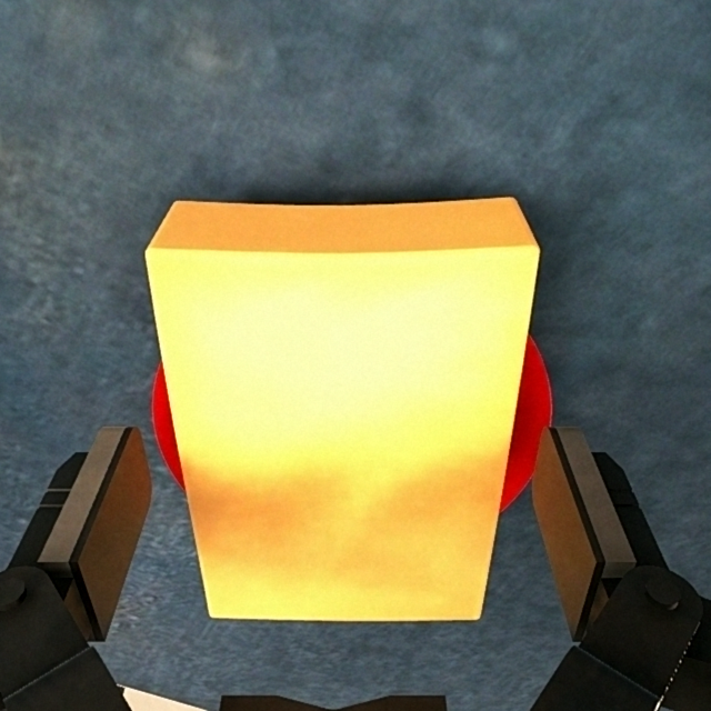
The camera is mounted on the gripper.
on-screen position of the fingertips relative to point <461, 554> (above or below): above
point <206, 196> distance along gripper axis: 3.0cm
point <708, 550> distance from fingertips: 14.0cm
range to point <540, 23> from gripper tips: 9.4cm
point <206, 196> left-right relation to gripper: left
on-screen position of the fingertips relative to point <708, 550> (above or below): above
